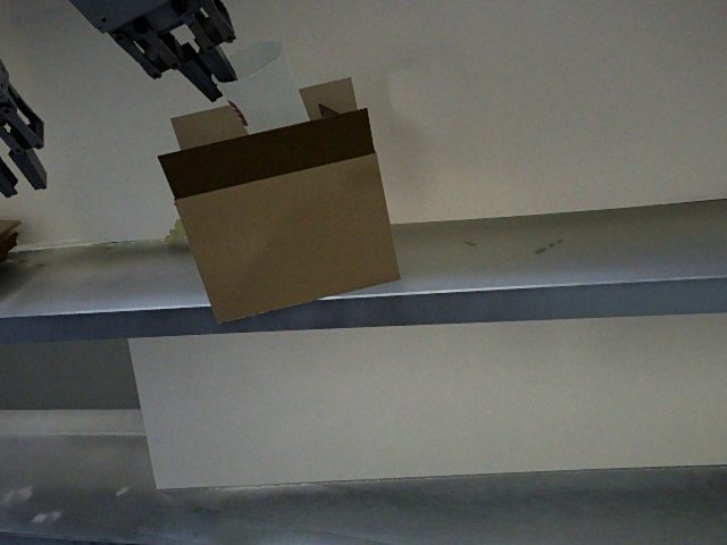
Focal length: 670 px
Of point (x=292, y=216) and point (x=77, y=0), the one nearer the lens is point (x=77, y=0).
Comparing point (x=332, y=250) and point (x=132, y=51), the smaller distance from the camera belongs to point (x=132, y=51).
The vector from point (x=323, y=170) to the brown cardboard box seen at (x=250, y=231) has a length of 0.090 m.
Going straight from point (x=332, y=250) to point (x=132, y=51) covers 0.250 m.
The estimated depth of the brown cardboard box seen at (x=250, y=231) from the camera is 0.640 m.
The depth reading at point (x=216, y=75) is 0.605 m.
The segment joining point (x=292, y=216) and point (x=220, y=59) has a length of 0.153 m.
